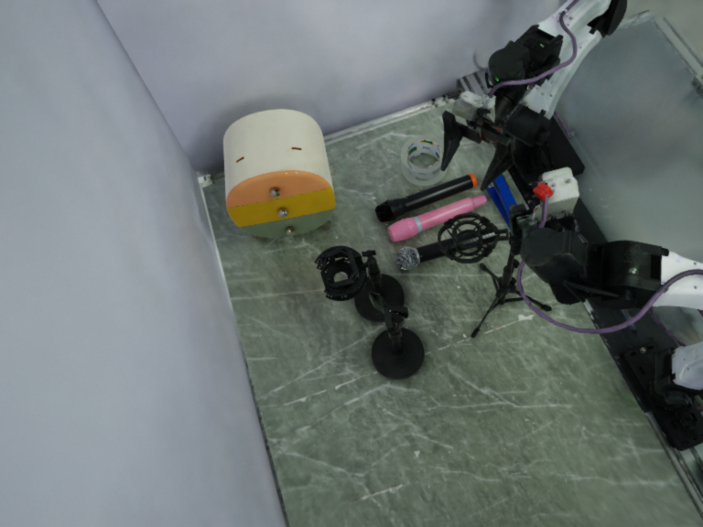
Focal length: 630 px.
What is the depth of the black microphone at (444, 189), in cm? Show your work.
True size ≈ 18.3 cm
Edges: (402, 205), (475, 178)
Size in pixels = √((475 − 402)² + (205 − 178)²) = 78 px
Distance from the camera = focal length × true size ÷ size in pixels = 630 × 18.3 ÷ 78 = 147.8 cm
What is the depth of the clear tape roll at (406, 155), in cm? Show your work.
True size ≈ 12.2 cm
Edges: (419, 135), (426, 185)
Size in pixels = √((426 − 419)² + (185 − 135)²) = 50 px
Distance from the camera = focal length × true size ÷ size in pixels = 630 × 12.2 ÷ 50 = 153.7 cm
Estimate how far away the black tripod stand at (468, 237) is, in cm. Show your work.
True size ≈ 10.1 cm
Edges: (442, 251), (494, 224)
Size in pixels = √((494 − 442)² + (251 − 224)²) = 59 px
Distance from the camera = focal length × true size ÷ size in pixels = 630 × 10.1 ÷ 59 = 107.8 cm
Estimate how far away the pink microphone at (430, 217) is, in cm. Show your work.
True size ≈ 24.0 cm
Edges: (389, 236), (483, 194)
Size in pixels = √((483 − 389)² + (236 − 194)²) = 103 px
Distance from the camera = focal length × true size ÷ size in pixels = 630 × 24.0 ÷ 103 = 146.8 cm
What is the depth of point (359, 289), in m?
1.202
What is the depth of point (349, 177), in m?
1.525
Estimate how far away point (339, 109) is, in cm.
158.0
